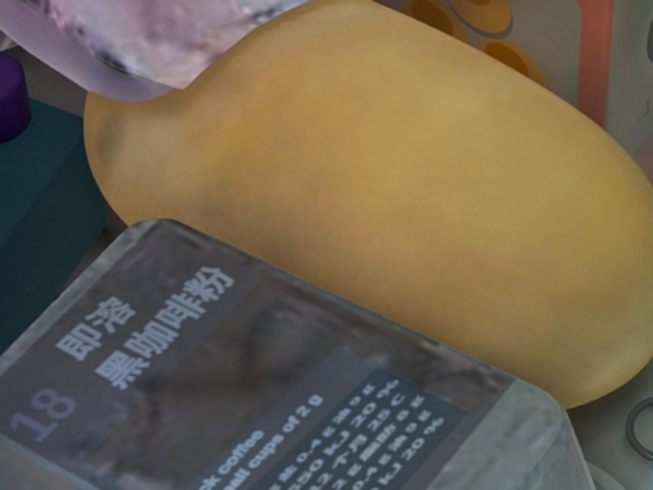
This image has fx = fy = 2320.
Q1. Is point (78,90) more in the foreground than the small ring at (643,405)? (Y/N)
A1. N.

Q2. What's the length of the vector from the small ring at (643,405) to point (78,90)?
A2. My estimate is 229 mm.

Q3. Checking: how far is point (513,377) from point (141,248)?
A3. Roughly 114 mm.

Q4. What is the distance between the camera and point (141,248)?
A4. Looks like 654 mm.

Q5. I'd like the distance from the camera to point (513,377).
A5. 616 mm, roughly.

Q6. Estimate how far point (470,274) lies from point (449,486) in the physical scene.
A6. Estimated: 64 mm.

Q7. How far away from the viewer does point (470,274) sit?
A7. 626 mm, roughly.

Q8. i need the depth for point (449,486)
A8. 592 mm.

